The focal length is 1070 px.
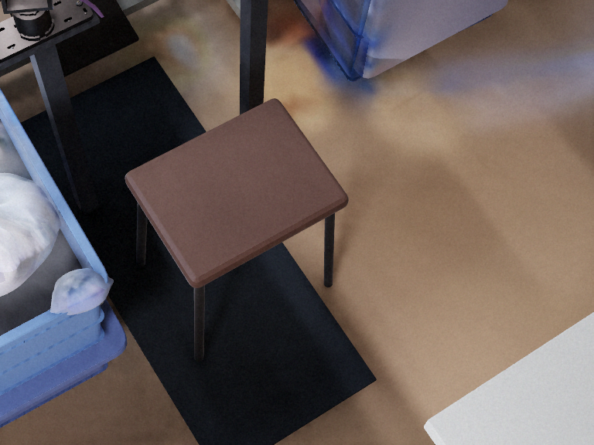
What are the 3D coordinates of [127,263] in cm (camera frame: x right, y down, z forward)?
(-39.7, 9.7, 250.3)

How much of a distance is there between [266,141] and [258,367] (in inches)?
22.10

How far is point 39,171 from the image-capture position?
77.83 inches

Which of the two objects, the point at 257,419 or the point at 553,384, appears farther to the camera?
the point at 257,419

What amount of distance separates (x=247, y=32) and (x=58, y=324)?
0.770 meters

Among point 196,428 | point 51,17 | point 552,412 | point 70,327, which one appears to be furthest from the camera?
point 196,428

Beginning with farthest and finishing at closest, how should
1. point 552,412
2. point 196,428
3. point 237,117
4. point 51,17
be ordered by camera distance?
1. point 196,428
2. point 237,117
3. point 51,17
4. point 552,412

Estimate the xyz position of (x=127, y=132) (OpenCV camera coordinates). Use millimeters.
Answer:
(-420, -223, 2647)

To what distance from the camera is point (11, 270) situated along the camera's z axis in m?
1.664

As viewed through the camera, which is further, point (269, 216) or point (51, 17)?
point (269, 216)

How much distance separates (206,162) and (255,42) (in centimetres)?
36.4

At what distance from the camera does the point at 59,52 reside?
265.1 cm

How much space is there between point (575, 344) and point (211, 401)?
0.945 meters

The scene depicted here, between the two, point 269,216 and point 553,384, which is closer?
point 553,384

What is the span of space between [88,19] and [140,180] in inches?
13.52

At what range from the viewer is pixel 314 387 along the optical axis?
2.403 metres

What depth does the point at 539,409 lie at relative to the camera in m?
1.660

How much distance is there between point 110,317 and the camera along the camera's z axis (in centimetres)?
221.3

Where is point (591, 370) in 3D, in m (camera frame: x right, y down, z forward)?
(0.465, 0.234, 1.691)

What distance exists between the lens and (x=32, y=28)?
1836 millimetres

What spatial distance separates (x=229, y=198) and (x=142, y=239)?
0.348m

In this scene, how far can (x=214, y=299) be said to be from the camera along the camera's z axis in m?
2.478

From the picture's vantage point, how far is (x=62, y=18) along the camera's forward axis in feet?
6.191
